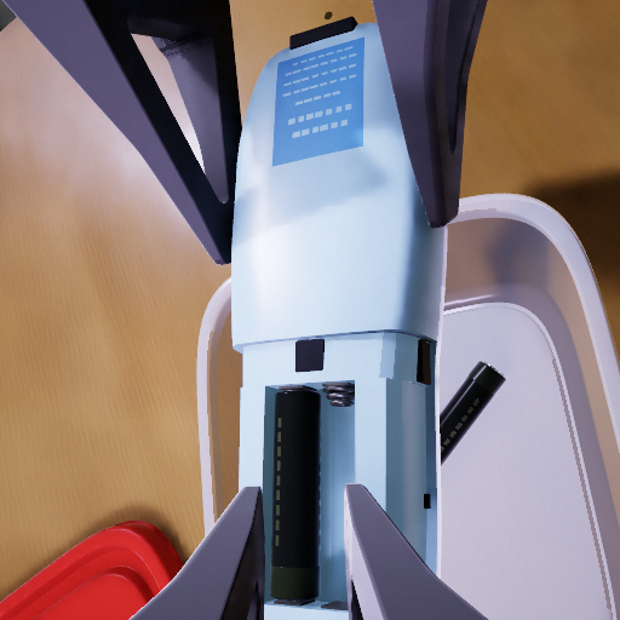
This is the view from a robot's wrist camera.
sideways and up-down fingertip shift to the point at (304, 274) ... 0.1 centimetres to the right and 2.2 centimetres up.
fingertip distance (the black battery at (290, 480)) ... 2.8 centimetres.
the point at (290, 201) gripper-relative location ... 0.2 centimetres to the left, 3.4 centimetres up and 6.7 centimetres forward.
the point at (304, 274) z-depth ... 15.2 centimetres.
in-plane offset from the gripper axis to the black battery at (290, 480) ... 0.3 centimetres to the left and 1.3 centimetres down.
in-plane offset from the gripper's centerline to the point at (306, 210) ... 0.2 centimetres to the right and 3.3 centimetres up.
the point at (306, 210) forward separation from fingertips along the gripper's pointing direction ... 6.3 centimetres.
